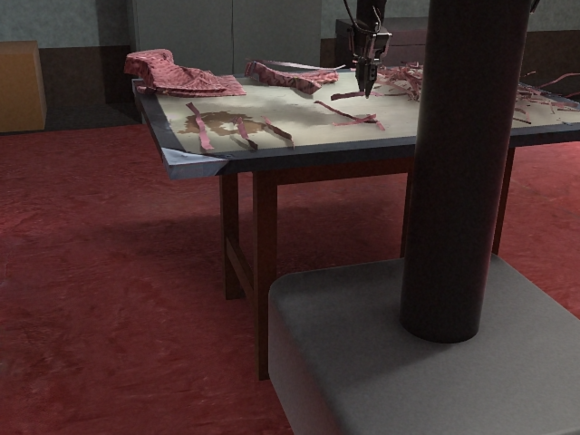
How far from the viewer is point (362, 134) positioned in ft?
3.66

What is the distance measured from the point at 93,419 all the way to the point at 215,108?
0.64 meters

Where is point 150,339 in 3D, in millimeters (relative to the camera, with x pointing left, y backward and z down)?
(314, -1463, 275)

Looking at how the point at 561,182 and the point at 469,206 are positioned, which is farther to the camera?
the point at 561,182

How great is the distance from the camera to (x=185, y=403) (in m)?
1.27

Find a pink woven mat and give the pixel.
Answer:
(230,85)

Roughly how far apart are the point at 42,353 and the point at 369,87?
0.90 meters

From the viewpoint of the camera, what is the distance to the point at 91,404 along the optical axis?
1.26 meters

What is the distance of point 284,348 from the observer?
3.578 feet

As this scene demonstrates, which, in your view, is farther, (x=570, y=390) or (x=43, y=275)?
(x=43, y=275)

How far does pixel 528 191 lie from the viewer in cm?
234.2

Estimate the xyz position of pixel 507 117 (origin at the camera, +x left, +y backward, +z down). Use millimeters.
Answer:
(-292, -873, -135)

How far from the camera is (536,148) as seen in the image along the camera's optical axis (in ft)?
9.30

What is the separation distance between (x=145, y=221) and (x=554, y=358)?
1.40 m

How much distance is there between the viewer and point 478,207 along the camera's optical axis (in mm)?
912

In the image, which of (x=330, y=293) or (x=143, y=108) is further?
(x=143, y=108)

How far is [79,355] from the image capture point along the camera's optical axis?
4.614 feet

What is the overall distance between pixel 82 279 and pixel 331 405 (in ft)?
3.38
